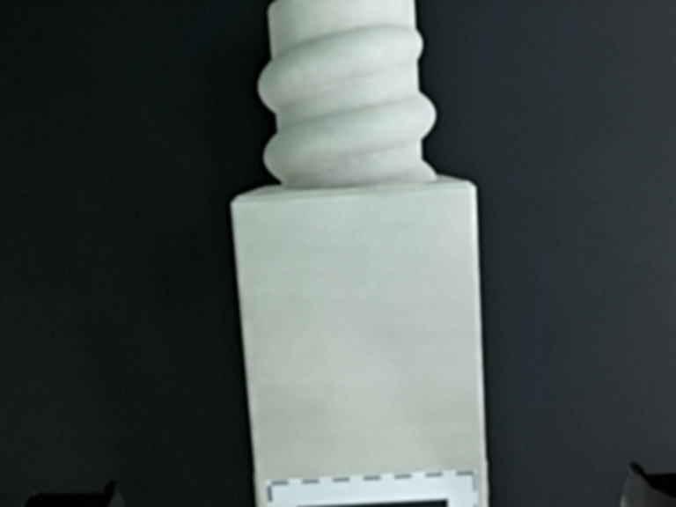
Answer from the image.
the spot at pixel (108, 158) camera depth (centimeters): 11.1
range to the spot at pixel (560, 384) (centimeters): 11.5
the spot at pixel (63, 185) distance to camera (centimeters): 11.2
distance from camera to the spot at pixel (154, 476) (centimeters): 11.9
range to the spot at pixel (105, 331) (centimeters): 11.6
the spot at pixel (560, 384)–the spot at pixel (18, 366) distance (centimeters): 9.5
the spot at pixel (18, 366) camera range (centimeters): 11.7
